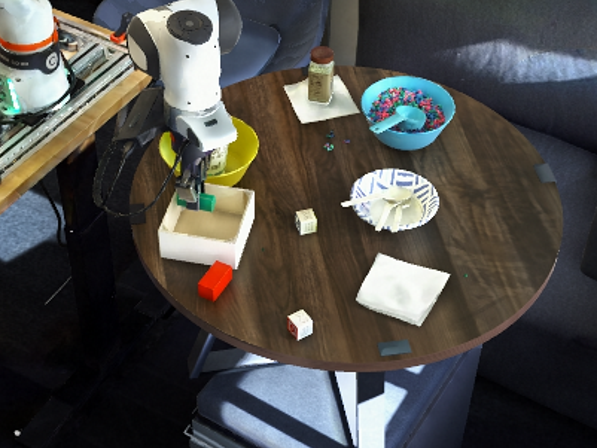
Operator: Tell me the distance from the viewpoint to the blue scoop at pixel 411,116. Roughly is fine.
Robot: 2.1 meters.
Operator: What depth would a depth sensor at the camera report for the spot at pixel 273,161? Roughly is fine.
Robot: 2.1 meters.
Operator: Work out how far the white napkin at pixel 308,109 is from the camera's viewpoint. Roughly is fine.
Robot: 2.2 meters.
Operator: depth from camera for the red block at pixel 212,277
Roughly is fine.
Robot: 1.8 meters.
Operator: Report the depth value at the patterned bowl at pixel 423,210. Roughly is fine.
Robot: 2.0 meters.
